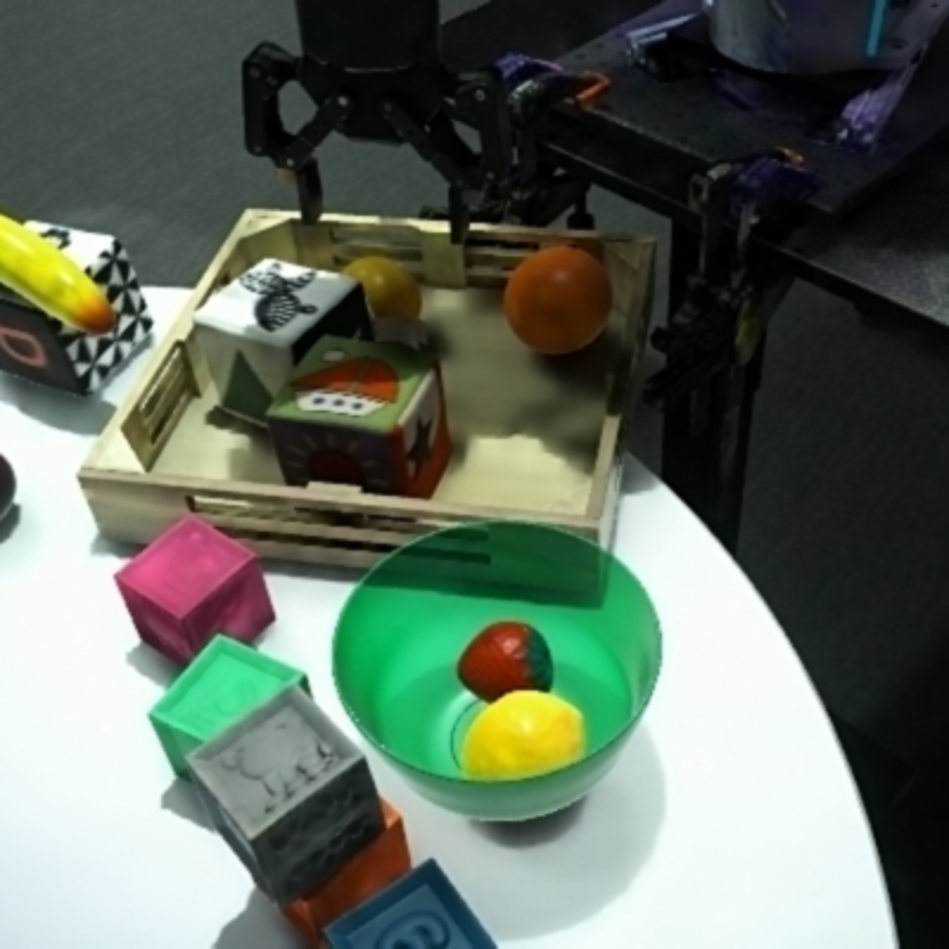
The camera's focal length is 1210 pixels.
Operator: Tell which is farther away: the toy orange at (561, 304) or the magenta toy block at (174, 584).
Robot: the toy orange
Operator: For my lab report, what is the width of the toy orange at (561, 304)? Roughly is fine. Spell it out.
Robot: seven centimetres
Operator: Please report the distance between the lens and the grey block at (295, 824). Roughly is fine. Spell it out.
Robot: forty-eight centimetres
